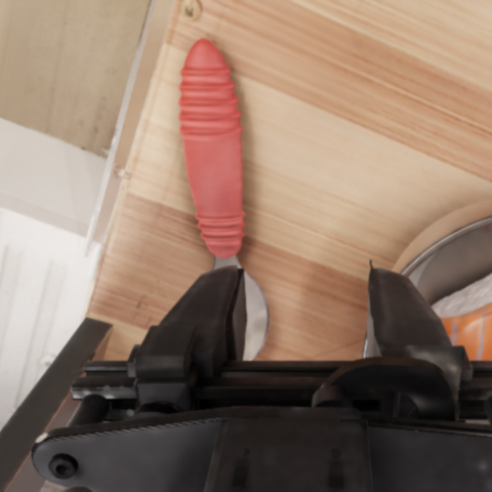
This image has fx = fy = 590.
As far as I can tell, the spoon at (211, 133) is 0.21 meters from the camera.
To line the gripper up with the spoon at (211, 133), it needs to move 0.04 meters left.
In gripper coordinates, the offset from the fingertips to the point at (480, 358) is 0.07 meters right, 0.05 meters down and 0.04 meters forward.
The straight-line distance between the gripper tips and the point at (171, 138) is 0.09 meters.
